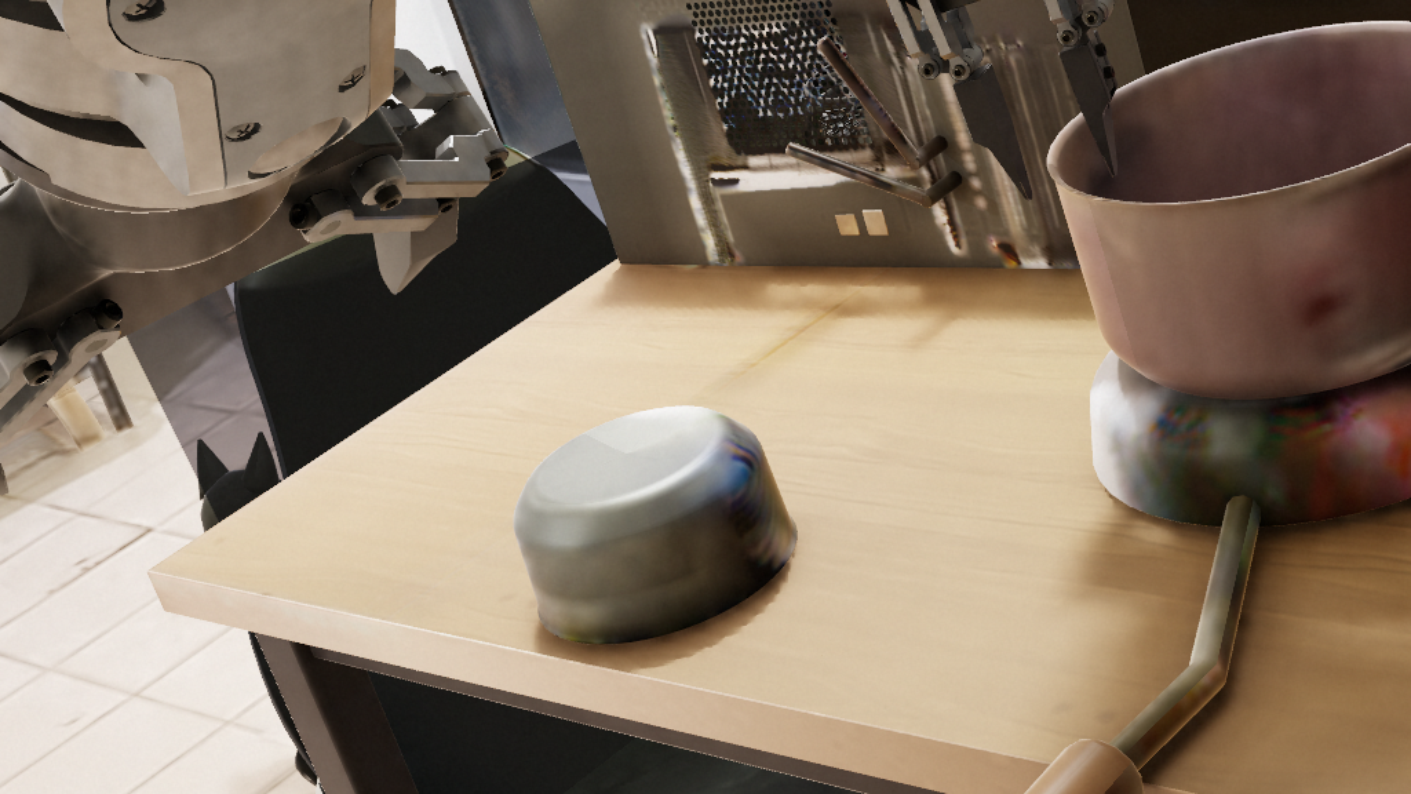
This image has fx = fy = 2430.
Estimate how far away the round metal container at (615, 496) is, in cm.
106.3
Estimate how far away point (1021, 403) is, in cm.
113.8
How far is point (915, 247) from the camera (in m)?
1.329
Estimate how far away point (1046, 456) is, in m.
1.080
